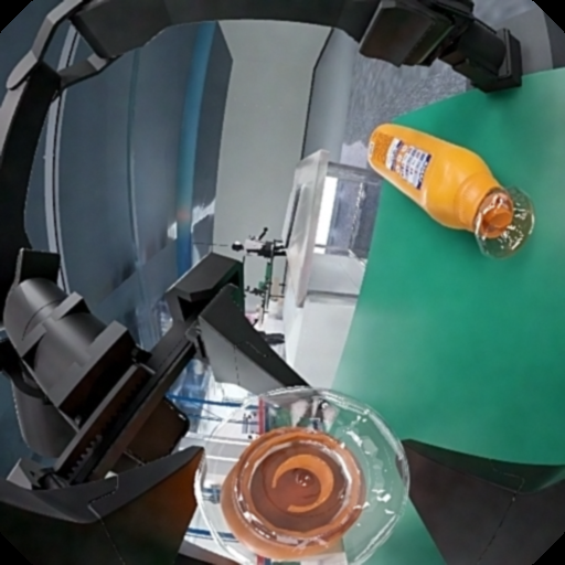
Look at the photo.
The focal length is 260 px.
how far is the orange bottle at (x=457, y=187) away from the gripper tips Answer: Looks like 9.1 in.
